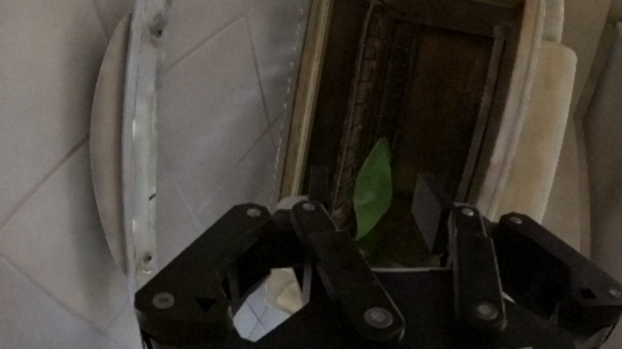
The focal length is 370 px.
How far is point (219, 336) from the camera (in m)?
0.073
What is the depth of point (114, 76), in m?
0.147
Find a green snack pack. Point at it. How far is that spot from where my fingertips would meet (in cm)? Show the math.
Where the fingertips would meet: pixel (370, 186), depth ≈ 17.2 cm
Green snack pack: pixel (370, 185), depth ≈ 34.6 cm
Forward = object depth - fingertip depth = 34.6 - 17.2 = 17.4 cm
Right of the fingertips ≈ 2.3 cm
Down from the fingertips ≈ 2.3 cm
Distance = sqrt(forward^2 + right^2 + down^2) = sqrt(17.4^2 + 2.3^2 + 2.3^2) = 17.7 cm
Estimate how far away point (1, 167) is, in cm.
12.0
